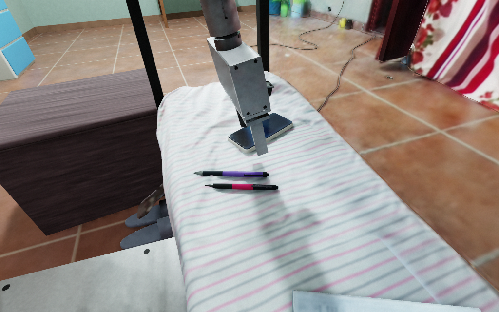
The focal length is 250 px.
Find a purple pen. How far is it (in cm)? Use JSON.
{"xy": [258, 175], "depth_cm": 48.6}
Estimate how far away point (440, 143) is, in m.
1.323
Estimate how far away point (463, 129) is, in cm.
141.0
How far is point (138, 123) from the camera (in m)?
0.874
